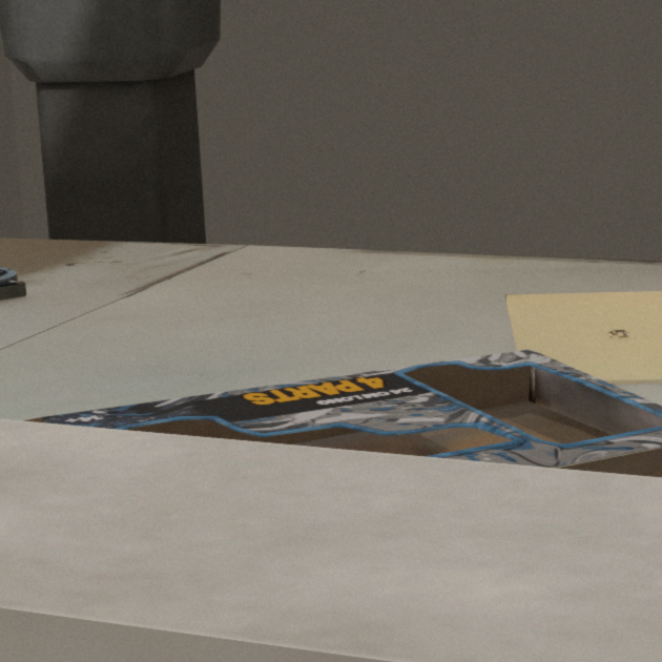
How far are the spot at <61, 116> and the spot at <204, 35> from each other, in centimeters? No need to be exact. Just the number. 12
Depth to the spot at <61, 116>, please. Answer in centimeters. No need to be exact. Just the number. 149
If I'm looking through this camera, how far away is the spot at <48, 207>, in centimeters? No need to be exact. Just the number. 151
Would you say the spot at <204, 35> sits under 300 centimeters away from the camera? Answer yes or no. yes
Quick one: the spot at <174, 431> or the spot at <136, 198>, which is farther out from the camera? spot at <136, 198>
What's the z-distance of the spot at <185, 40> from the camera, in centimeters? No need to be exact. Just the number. 146
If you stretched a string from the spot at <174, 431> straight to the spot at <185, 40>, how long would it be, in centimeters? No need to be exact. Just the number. 65
